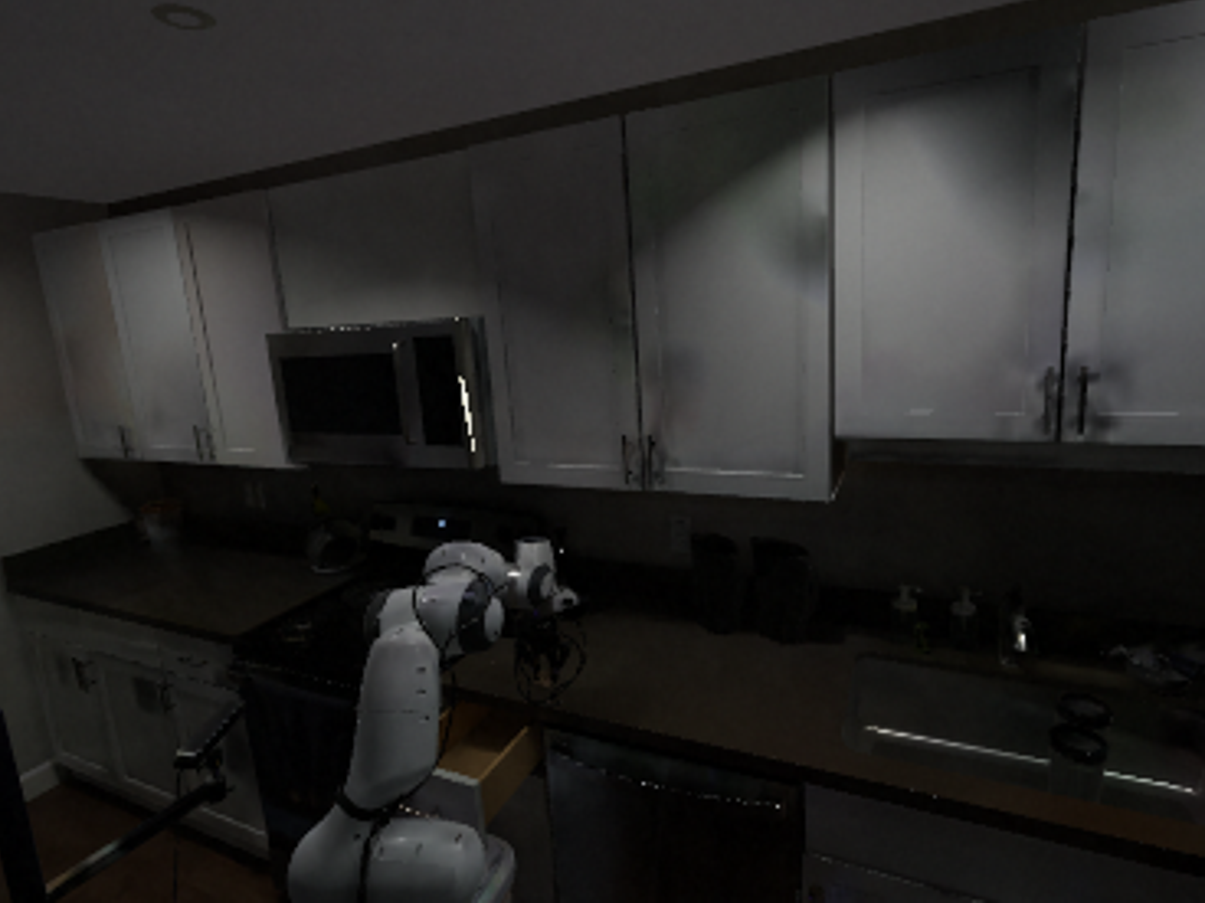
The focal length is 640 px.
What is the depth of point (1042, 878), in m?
1.14
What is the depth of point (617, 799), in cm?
149.3
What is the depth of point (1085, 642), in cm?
157.6
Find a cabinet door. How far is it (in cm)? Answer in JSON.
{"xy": [584, 358], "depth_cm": 167.2}
